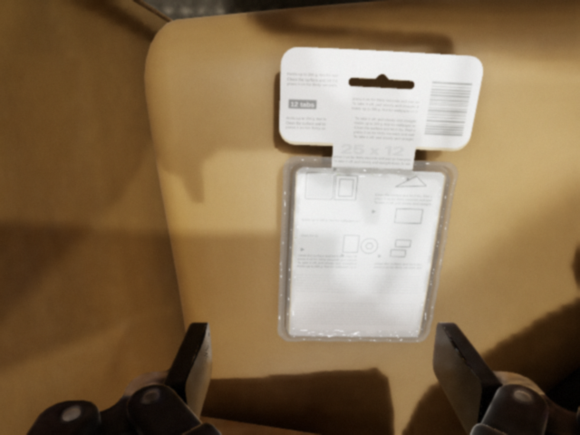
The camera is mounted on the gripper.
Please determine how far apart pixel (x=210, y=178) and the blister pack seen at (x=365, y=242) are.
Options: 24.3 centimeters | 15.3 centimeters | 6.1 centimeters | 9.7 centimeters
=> 9.7 centimeters
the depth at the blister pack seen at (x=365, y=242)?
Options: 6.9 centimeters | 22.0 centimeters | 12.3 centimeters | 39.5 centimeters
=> 22.0 centimeters
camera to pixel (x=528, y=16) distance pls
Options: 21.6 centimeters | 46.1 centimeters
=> 21.6 centimeters
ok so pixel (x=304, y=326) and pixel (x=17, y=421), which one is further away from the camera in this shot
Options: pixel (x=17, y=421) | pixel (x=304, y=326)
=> pixel (x=304, y=326)
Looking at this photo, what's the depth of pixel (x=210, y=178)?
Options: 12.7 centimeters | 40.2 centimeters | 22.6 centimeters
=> 22.6 centimeters
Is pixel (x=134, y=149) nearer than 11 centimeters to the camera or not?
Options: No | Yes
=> No
